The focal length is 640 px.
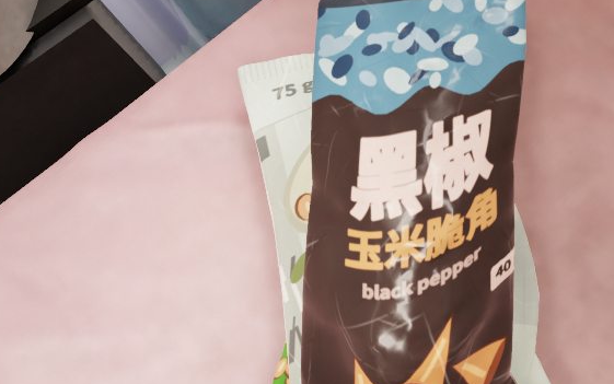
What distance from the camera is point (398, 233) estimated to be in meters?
0.21

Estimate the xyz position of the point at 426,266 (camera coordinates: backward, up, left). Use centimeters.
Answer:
(-20.8, -2.4, -3.9)

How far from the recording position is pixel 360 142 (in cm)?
23.1

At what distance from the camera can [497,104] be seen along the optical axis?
23.0cm

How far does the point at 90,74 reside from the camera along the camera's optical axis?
425 millimetres

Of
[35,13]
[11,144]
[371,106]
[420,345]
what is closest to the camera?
[420,345]

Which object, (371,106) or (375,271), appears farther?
(371,106)

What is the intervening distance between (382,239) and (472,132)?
50mm

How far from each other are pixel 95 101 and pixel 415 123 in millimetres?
296

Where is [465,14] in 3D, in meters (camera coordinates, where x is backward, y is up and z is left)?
(-0.243, 0.069, -0.062)

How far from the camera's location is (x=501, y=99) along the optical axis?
0.23 metres

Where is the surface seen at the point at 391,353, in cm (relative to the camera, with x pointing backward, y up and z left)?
(-20.7, -5.1, -2.7)

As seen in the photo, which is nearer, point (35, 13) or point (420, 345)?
point (420, 345)

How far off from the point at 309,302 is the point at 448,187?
69 millimetres

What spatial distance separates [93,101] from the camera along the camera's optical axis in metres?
0.45

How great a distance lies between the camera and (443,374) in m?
0.21

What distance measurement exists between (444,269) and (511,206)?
3.8 cm

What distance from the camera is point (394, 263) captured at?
21.2 centimetres

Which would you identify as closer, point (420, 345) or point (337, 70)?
point (420, 345)

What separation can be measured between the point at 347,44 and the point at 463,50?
0.154 feet

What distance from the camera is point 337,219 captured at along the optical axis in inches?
9.18

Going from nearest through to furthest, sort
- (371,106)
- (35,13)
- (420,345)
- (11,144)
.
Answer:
1. (420,345)
2. (371,106)
3. (35,13)
4. (11,144)
